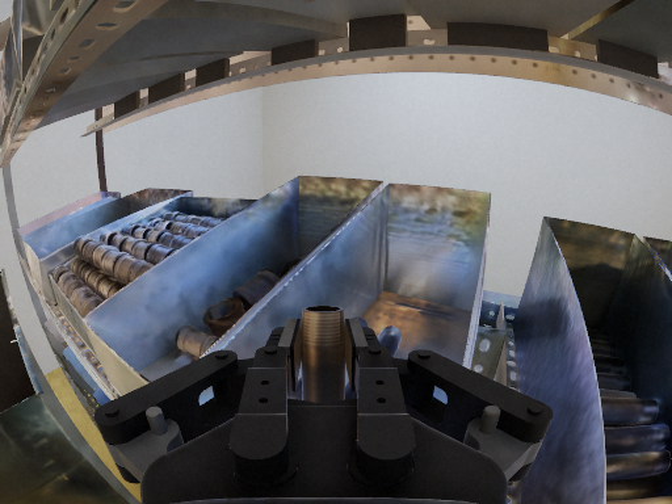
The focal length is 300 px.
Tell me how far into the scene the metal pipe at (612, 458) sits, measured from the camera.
about 102 millimetres

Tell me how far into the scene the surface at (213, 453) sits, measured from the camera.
about 56 millimetres

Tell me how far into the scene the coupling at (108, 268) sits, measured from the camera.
about 286 millimetres

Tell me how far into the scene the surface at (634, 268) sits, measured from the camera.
about 212 millimetres

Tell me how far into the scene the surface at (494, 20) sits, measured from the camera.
about 179 millimetres

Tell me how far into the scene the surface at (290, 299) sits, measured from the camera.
about 208 millimetres

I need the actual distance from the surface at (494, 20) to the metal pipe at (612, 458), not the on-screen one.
about 338 millimetres

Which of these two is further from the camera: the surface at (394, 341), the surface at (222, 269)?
the surface at (222, 269)

